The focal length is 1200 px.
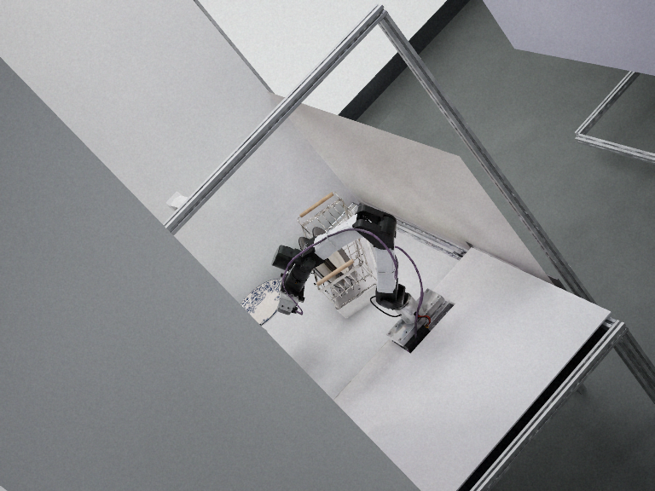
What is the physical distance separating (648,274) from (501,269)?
980mm

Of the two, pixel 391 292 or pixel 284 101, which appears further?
pixel 391 292

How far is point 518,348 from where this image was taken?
11.238 ft

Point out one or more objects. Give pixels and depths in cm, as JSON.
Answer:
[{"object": "wire dish rack", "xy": [347, 265], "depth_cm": 387.6}]

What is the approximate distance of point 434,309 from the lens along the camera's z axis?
3.738 meters

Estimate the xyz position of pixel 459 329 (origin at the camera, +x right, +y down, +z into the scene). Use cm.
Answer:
(40.0, 25.5, 363.1)

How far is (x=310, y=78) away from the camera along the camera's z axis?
2.947 m

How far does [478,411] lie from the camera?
3349mm

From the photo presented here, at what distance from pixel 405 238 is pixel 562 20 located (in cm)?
95.3

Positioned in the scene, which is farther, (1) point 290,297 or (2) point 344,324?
(2) point 344,324

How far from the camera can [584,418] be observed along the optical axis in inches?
163.28

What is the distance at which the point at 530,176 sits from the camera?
526.3cm

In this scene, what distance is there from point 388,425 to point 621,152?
5.888 ft

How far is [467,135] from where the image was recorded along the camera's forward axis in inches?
127.38

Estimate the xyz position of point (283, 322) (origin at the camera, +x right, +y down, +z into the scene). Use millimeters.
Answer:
(-155, 272, 4217)

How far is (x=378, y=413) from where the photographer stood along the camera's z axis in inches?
141.37

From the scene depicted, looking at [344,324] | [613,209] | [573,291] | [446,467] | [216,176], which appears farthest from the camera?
[613,209]

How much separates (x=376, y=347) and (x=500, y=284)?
17.86 inches
